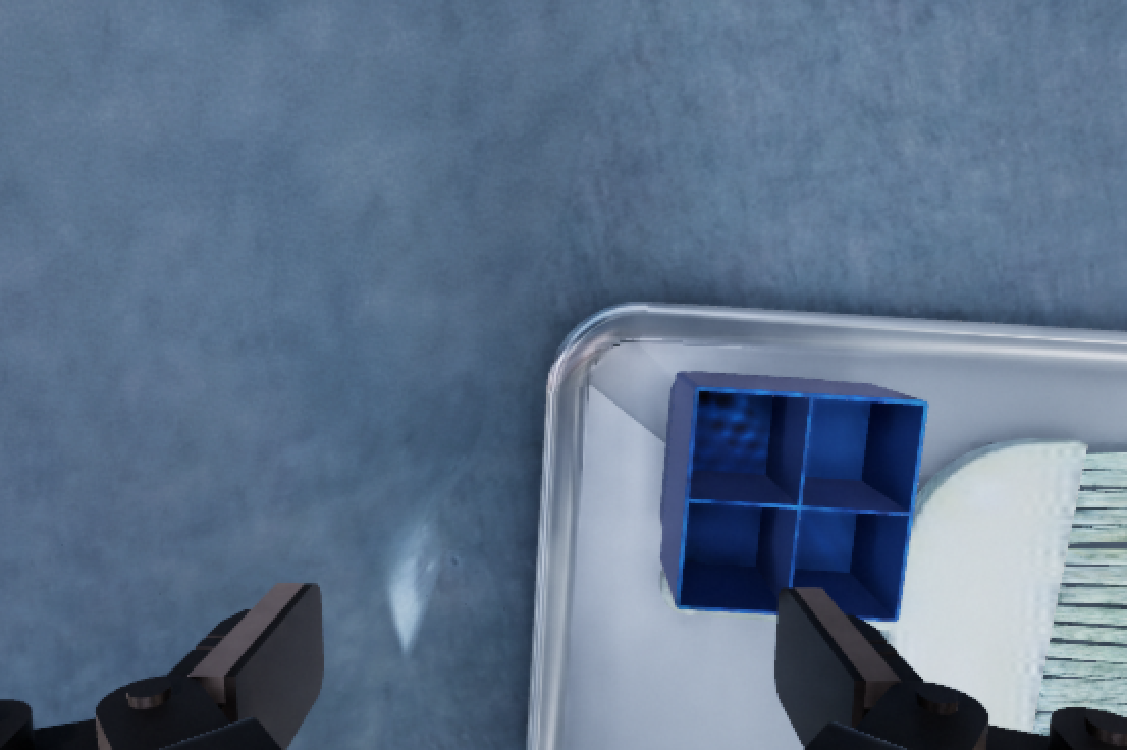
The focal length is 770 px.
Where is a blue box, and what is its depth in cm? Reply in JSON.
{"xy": [732, 479], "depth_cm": 23.6}
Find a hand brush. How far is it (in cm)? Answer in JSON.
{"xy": [967, 614], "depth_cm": 27.0}
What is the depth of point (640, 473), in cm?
27.2
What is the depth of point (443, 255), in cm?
26.1
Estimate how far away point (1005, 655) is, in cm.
27.2
